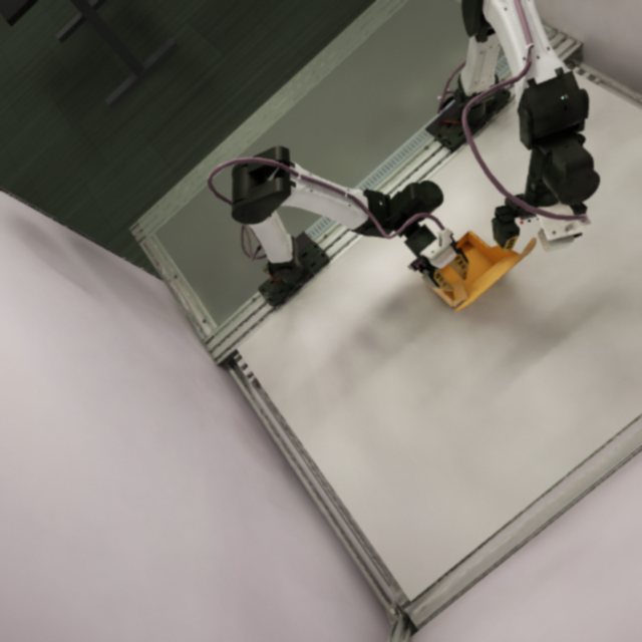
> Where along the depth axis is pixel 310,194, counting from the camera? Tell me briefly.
The depth is 74.1 centimetres.
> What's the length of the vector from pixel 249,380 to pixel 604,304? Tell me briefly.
Estimated: 83.4 centimetres.
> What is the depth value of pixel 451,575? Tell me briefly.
Pixel 451,575 sits about 85.5 centimetres away.
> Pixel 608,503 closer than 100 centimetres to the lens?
yep
